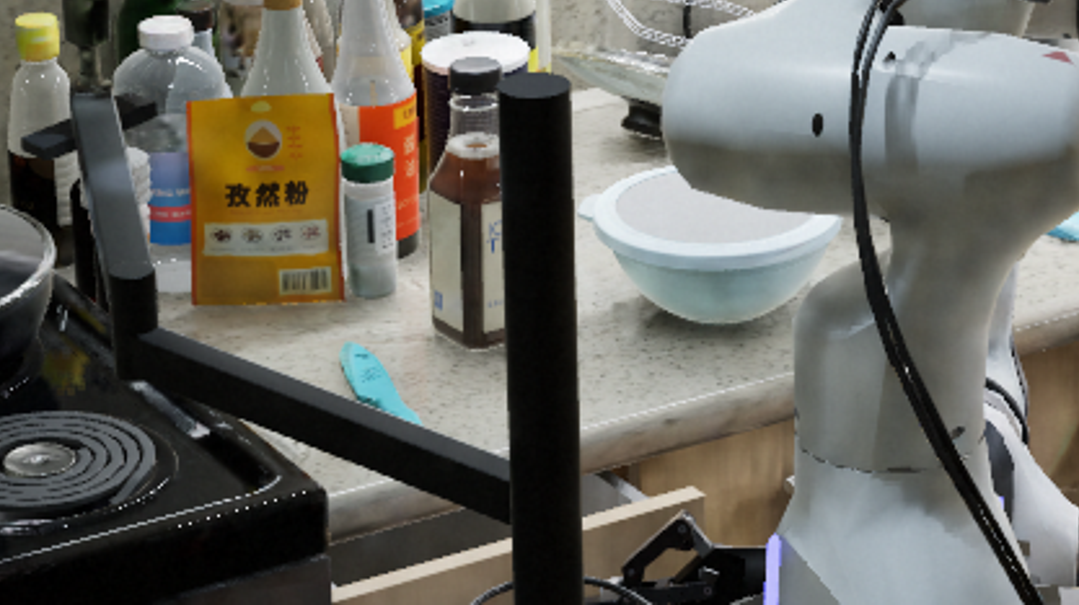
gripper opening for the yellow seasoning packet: 0.11m
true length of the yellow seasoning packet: 0.17m
